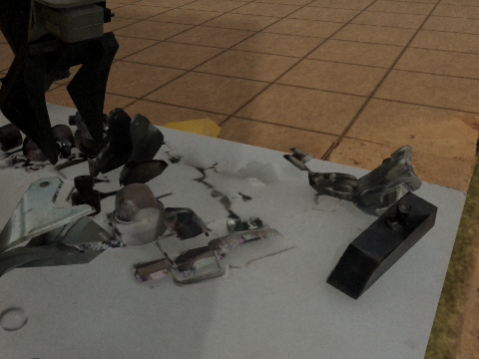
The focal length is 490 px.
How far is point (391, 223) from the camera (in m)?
0.46
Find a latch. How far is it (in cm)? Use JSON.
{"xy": [162, 268], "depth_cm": 48.3}
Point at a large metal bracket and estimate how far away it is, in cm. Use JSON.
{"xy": [78, 237], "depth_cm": 47.2}
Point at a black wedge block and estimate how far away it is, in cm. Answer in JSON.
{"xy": [402, 219], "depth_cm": 45.6}
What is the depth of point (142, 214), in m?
0.51
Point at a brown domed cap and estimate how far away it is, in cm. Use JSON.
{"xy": [134, 205], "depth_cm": 50.6}
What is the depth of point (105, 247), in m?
0.45
